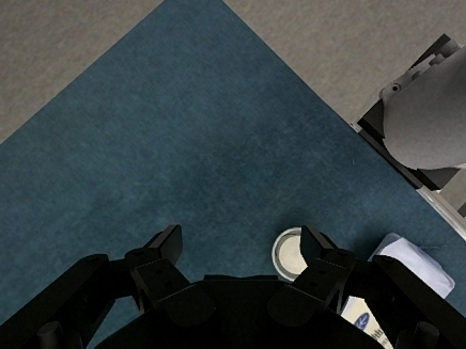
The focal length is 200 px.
* **distance from fingertips to the spot at pixel <392, 125>:** 32.0 centimetres
* **the spot at pixel <412, 119> along-axis offset from the fingertips:** 16.7 centimetres
* **end effector tip to the spot at pixel <292, 252> distance:** 16.0 centimetres
* **finger alignment to the spot at pixel <412, 119>:** right: 24.1 centimetres; up: 10.1 centimetres
